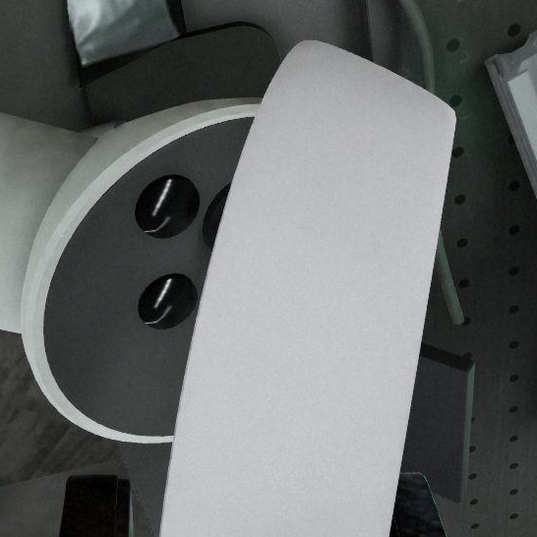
> Looking at the gripper, is the small silvery packet at [135, 17] off to its left or its right?
left
> How far away does the small silvery packet at [135, 17] sit from the point where this was shot?
0.338 m
